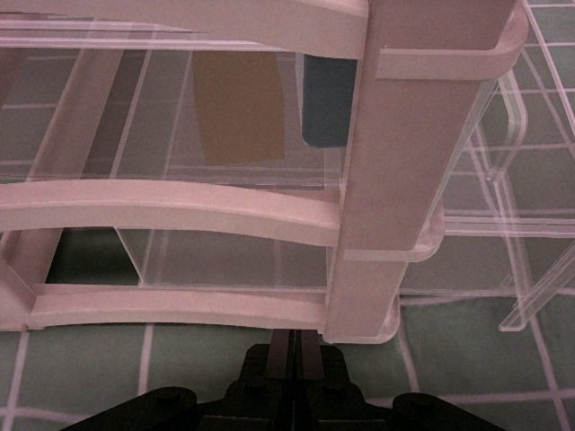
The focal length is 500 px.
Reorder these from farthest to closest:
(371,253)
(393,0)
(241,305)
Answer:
(241,305) > (371,253) > (393,0)

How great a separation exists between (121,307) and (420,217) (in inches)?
4.26

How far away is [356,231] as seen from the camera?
12.3 centimetres

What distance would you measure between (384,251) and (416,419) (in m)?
0.044

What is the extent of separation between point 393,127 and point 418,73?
0.013 metres

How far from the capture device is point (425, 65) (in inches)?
3.25

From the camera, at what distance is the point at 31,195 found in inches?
4.90

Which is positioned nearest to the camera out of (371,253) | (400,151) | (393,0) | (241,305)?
(393,0)

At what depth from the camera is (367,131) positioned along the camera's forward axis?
0.313 feet

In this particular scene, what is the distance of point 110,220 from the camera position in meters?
0.128

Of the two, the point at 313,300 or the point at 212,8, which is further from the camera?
the point at 313,300

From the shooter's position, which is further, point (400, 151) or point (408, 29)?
point (400, 151)

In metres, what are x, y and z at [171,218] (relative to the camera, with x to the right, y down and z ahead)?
(-0.029, 0.001, 0.126)

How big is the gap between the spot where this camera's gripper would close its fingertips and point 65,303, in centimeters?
8.6

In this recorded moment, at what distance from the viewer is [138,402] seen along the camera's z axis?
104mm

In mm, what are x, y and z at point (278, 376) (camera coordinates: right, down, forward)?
(-2, 38, 120)

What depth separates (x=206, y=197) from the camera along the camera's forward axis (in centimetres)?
12.4

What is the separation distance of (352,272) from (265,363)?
0.113 feet

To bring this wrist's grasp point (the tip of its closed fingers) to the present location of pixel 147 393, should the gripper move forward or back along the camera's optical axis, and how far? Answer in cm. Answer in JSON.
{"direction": "back", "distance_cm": 4.1}

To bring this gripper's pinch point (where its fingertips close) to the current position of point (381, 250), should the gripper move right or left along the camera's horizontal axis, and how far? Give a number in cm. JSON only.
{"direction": "right", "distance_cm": 2.2}

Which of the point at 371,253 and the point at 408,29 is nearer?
the point at 408,29

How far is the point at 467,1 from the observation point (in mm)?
73

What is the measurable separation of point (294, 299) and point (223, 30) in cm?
12.4

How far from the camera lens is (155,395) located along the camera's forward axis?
0.105 m

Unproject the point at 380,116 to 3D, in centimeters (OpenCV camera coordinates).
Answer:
(1.7, -1.8, 9.2)

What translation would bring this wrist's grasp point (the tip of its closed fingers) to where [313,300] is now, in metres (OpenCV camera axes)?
(0.007, -0.014, 0.038)

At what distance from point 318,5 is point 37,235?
6.72 inches
